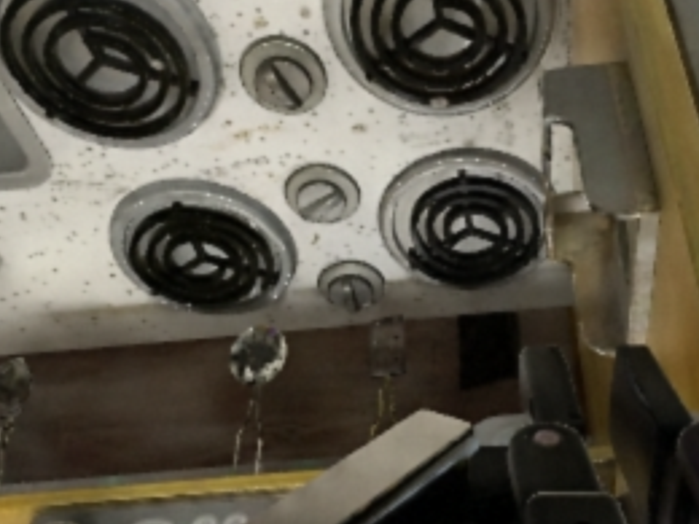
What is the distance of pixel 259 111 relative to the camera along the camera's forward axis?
1.905ft

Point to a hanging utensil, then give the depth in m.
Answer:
[391,364], 0.615 m

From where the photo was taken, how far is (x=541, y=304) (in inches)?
27.22

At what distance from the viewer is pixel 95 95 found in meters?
0.566

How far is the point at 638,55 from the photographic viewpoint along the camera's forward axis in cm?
26.6

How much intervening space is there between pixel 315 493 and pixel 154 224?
549mm

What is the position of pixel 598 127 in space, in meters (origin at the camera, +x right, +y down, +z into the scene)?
(0.080, -0.042, 0.267)

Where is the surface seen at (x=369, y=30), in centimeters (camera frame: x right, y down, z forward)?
(1.6, -13.3, 52.4)

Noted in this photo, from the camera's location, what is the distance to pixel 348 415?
0.663 m

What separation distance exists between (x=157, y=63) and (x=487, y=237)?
247mm

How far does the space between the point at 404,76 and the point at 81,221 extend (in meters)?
0.277

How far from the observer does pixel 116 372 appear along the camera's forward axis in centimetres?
74.8

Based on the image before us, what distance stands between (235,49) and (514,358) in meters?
0.306

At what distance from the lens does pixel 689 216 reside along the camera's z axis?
21.1 cm

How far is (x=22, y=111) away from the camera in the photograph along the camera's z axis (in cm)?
59.9
